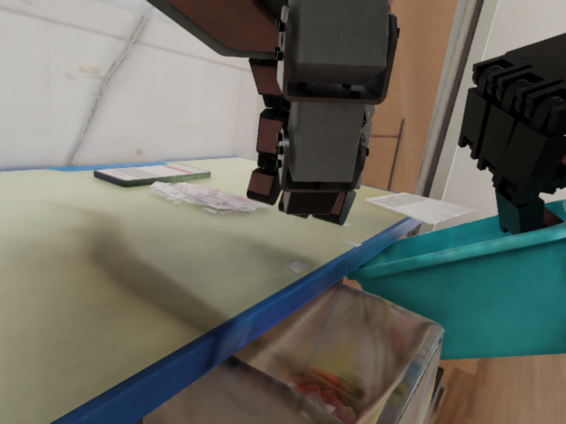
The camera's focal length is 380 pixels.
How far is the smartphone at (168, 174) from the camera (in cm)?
57.3
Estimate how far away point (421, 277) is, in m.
0.345
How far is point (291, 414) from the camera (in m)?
0.213
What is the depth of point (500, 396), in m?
1.303
